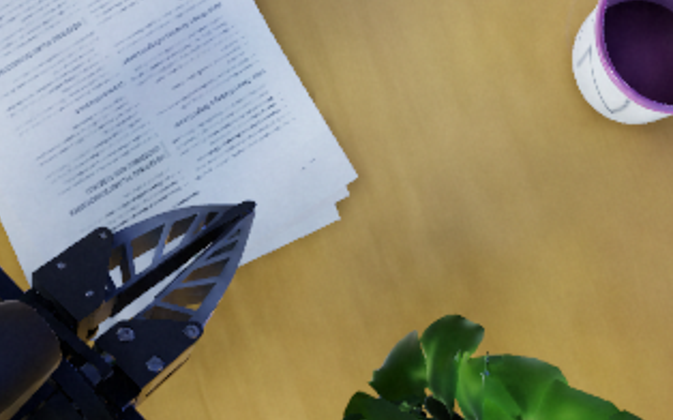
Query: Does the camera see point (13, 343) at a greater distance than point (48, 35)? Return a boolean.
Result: false
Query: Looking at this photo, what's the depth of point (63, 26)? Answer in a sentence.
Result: Along the camera's viewing axis, point (63, 26) is 50.6 centimeters out.
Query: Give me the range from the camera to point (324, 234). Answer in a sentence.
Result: From where the picture was taken, point (324, 234) is about 49.0 centimeters away.
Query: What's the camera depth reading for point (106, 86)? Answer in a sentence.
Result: The range from the camera to point (106, 86) is 50.3 centimeters.
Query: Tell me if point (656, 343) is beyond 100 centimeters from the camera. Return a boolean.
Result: false
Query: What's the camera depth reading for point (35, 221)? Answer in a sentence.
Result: The z-distance from the camera to point (35, 221) is 50.9 centimeters.
